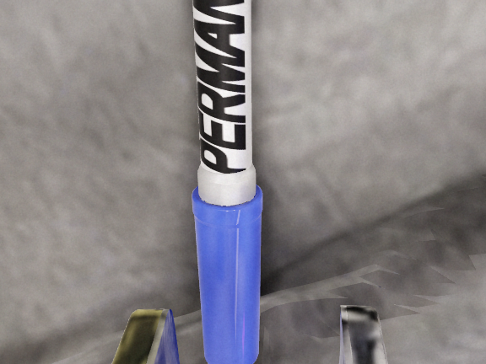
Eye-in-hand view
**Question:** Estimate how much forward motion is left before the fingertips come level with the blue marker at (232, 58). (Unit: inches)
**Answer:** 0.7 inches.

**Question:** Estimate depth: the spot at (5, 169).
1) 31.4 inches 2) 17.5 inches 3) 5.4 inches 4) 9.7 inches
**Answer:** 3

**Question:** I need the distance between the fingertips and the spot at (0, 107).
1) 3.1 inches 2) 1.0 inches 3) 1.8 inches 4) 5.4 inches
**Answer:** 1

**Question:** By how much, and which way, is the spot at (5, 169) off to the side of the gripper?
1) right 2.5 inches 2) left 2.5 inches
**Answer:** 2

